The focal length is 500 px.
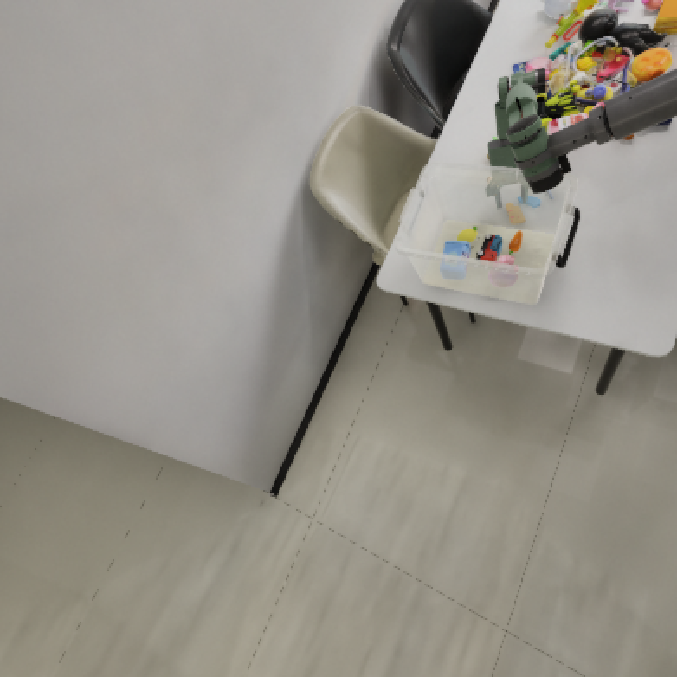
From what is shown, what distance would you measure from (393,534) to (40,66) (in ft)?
5.864

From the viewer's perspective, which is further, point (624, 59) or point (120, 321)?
point (624, 59)

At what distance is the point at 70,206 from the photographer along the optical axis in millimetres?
1039

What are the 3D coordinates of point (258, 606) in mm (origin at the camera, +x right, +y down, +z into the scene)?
(-320, 1074, 1988)

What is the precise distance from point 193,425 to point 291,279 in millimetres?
619

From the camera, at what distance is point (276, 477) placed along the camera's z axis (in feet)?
6.948

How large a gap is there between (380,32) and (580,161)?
94.6 centimetres

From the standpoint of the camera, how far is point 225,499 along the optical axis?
2222mm

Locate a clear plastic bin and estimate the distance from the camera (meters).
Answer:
(542, 225), 1.399 meters

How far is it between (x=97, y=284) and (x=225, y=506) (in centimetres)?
137.5

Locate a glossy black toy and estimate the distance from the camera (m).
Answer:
(603, 21), 1.546 m

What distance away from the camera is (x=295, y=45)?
4.933ft

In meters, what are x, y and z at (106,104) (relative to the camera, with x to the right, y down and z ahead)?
(-0.486, -0.487, 1.049)

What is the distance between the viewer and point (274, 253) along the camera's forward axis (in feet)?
5.542

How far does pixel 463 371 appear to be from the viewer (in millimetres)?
2099

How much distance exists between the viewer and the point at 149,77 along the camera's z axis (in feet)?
3.667

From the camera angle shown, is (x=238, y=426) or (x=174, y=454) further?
(x=238, y=426)

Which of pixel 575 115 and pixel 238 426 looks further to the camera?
pixel 238 426

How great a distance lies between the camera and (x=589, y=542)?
1.715 metres
